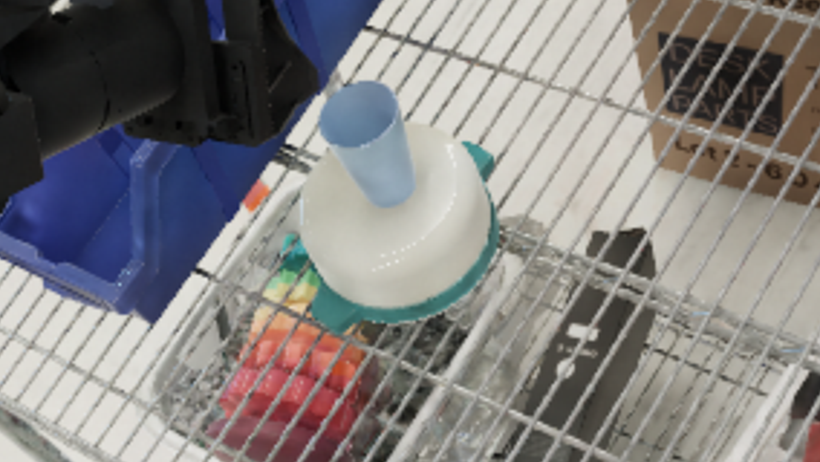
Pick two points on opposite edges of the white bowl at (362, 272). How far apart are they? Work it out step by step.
True size ≈ 12.7 cm
Edges: (300, 238), (495, 211)
Size in pixels = √((495 − 300)² + (238 − 211)²) = 197 px
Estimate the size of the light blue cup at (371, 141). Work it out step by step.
True size ≈ 8.0 cm
Edges: (344, 86), (401, 201)
Size in pixels = √((401 − 344)² + (201 − 86)²) = 128 px
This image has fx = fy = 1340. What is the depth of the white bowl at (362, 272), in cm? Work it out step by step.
Depth = focal length × true size / size in pixels = 1340 × 12.7 / 197 = 86.4 cm
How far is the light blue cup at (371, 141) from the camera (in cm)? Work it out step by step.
Depth = focal length × true size / size in pixels = 1340 × 8.0 / 128 = 83.8 cm
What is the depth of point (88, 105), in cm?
58.8
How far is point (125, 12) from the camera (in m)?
0.610
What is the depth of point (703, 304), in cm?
81.2
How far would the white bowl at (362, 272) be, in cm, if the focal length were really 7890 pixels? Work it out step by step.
Depth = focal length × true size / size in pixels = 7890 × 12.7 / 197 = 508.6 cm
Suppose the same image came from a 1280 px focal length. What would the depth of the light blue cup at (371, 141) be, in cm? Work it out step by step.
Depth = focal length × true size / size in pixels = 1280 × 8.0 / 128 = 80.0 cm
